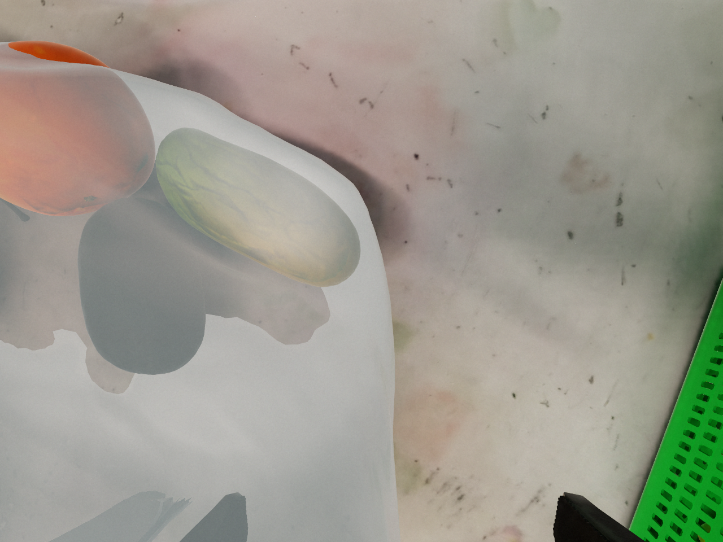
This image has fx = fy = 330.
The camera is separated from the large orange by 13.8 cm.
Moving straight along its axis, the tool tip reaches the level of the surface at (709,195) after 14.9 cm.
The side offset from the fingertips to the large orange works out to 14.9 cm left.
Depth-wise, along the approach, the surface at (616,327) lies in front of the fingers by 12.8 cm.
Depth aside, aligning with the surface at (709,195) needs a move of 20.7 cm right and 7.0 cm up.
Aligning the claw with the surface at (88,38) in the end effector's frame takes 17.6 cm left and 16.4 cm up.
